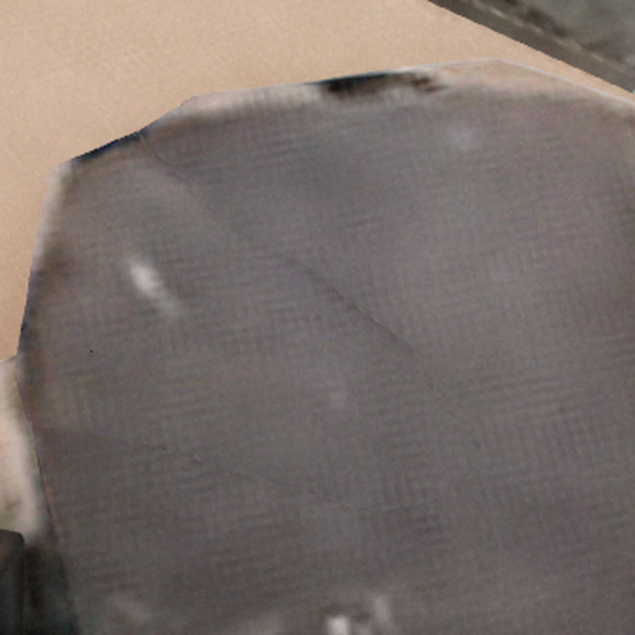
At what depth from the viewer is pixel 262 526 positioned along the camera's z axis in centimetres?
10.7

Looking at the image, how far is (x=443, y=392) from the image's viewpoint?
0.116 metres

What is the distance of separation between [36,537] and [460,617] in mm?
37

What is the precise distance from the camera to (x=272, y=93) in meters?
0.126

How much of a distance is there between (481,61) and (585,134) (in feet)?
0.044

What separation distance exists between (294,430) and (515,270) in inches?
1.07

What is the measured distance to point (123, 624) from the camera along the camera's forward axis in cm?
10.0

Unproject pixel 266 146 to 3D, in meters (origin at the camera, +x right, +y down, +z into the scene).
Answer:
(-0.005, -0.017, 0.123)

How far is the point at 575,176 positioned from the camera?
124 millimetres

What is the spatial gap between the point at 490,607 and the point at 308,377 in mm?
26

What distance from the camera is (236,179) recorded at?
0.122m

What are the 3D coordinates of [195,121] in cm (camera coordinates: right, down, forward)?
(-1.2, -1.9, 12.4)

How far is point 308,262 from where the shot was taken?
12.0cm

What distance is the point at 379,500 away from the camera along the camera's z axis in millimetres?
110

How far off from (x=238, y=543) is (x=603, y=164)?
0.173ft

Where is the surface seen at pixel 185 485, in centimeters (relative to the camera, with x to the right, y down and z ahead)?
(-1.2, 1.5, 10.7)

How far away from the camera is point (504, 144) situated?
0.125 m
